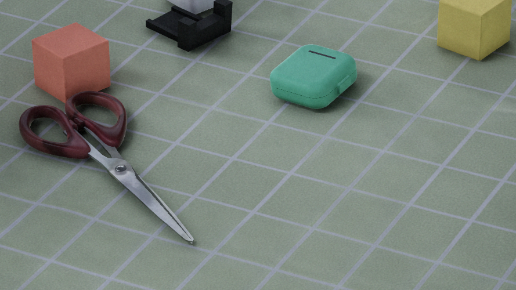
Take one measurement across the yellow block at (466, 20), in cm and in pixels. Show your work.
Physical span ≈ 4.8 cm
Edges: (438, 19), (510, 23)
Apparent span = √((510 - 438)² + (23 - 19)²) = 72 px
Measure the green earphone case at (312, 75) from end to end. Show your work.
Physical span ≈ 4.6 cm
Edges: (277, 66), (349, 86)
Apparent span = √((349 - 277)² + (86 - 66)²) = 75 px
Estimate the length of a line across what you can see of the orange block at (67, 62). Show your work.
Physical span ≈ 5.2 cm
Edges: (34, 75), (109, 48)
Apparent span = √((109 - 34)² + (75 - 48)²) = 80 px
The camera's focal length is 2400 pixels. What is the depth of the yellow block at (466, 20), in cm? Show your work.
Distance = focal length · physical span / apparent span = 2400 · 4.8 / 72 = 160.0 cm
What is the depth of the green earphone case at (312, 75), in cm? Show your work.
Distance = focal length · physical span / apparent span = 2400 · 4.6 / 75 = 147.2 cm
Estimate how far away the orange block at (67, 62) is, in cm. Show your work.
Distance = focal length · physical span / apparent span = 2400 · 5.2 / 80 = 156.0 cm
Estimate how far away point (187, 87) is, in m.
1.508
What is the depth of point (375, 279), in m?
1.321
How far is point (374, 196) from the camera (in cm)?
139.5
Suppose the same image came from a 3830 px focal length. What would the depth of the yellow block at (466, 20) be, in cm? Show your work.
Distance = focal length · physical span / apparent span = 3830 · 4.8 / 72 = 255.3 cm
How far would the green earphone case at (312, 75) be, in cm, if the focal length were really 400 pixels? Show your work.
Distance = focal length · physical span / apparent span = 400 · 4.6 / 75 = 24.5 cm
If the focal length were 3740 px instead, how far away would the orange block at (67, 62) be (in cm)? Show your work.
Distance = focal length · physical span / apparent span = 3740 · 5.2 / 80 = 243.1 cm
